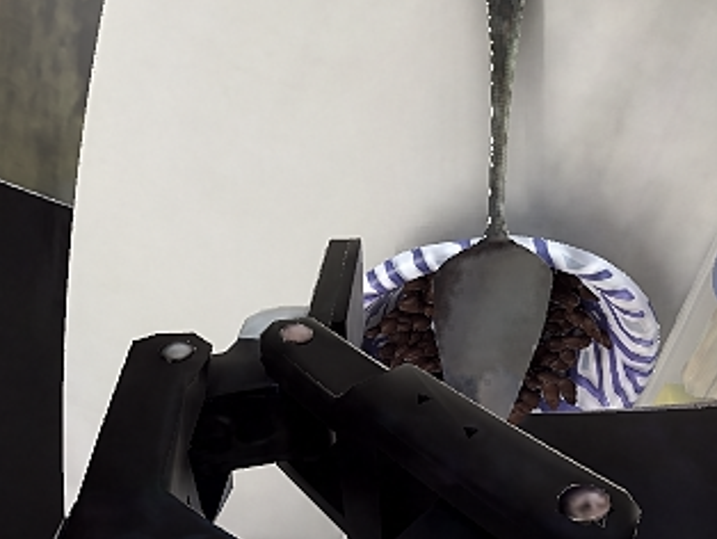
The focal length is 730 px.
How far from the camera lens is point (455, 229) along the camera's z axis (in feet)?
1.031

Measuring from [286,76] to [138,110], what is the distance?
6.6 centimetres

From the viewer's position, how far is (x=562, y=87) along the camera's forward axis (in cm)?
26.8

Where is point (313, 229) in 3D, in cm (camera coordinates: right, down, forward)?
(-2.0, -1.7, 32.0)

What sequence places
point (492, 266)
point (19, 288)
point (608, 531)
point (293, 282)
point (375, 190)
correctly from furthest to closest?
point (19, 288) > point (293, 282) > point (375, 190) > point (492, 266) > point (608, 531)

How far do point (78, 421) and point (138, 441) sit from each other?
0.372m

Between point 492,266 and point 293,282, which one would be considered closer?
point 492,266

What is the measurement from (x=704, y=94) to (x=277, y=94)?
17.2 cm

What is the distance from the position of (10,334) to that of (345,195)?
1618 millimetres

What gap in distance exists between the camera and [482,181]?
0.298 metres

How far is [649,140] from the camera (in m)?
0.279

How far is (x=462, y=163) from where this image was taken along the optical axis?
0.293m

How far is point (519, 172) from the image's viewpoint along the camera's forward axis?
29.4cm

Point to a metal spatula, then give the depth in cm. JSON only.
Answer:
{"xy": [480, 291], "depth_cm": 27.9}

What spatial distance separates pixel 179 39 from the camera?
269mm

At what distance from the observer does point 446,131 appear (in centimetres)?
28.5

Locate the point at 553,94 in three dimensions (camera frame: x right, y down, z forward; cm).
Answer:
(7.6, -6.7, 27.1)

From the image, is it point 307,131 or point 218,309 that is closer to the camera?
point 307,131
